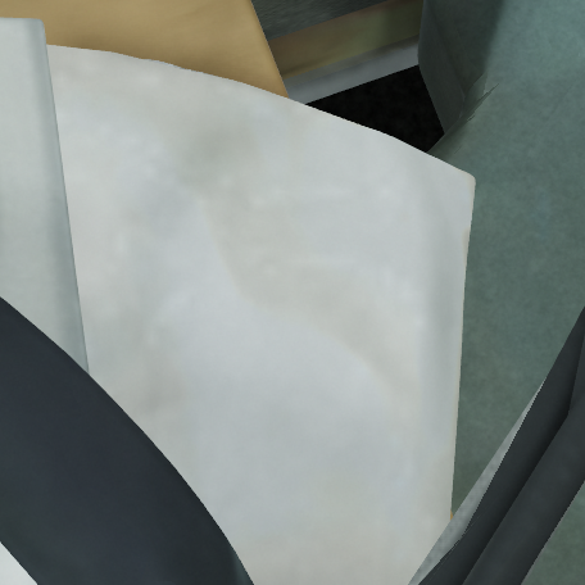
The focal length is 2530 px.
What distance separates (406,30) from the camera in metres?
1.145

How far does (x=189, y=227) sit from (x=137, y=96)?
36 millimetres

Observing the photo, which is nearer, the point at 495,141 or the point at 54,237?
the point at 54,237

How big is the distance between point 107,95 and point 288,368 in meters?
0.078

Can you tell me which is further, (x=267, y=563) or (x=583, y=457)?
(x=267, y=563)

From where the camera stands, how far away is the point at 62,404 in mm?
260

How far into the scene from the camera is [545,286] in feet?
3.115

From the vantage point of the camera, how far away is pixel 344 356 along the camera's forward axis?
588 mm

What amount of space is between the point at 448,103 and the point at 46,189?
634 millimetres

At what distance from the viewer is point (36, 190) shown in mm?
409

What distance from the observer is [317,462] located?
23.00 inches

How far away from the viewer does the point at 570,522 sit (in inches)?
36.58

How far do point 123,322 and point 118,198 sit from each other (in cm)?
2.9

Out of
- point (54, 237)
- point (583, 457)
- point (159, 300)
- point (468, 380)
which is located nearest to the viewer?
point (583, 457)

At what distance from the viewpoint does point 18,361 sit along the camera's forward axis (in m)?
0.262

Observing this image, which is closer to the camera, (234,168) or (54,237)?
(54,237)

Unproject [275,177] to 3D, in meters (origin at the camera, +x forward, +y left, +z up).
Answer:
(0.594, 0.004, 0.027)

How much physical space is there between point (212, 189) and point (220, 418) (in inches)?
2.10

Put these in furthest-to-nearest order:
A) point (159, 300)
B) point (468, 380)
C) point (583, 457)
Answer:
point (468, 380), point (159, 300), point (583, 457)

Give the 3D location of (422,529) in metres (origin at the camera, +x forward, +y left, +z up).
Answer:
(0.588, -0.030, -0.055)

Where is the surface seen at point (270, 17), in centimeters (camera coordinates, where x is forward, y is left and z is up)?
(104.2, 0.9, 11.3)

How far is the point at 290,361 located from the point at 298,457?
0.073ft

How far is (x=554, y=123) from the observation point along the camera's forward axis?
3.167ft
